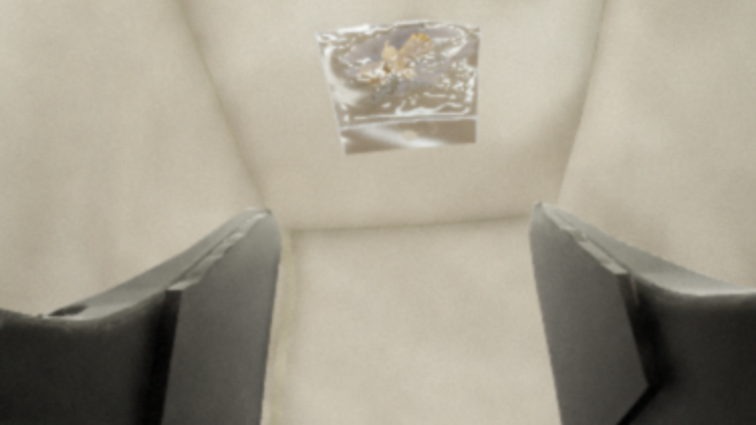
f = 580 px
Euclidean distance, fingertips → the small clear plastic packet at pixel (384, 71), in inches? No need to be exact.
3 inches.
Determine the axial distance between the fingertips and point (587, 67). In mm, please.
83 millimeters.
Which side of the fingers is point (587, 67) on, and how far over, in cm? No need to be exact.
Right 7 centimeters.
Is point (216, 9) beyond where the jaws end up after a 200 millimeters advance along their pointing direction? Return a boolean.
False
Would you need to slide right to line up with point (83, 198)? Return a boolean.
False
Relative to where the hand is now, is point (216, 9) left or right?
Left.
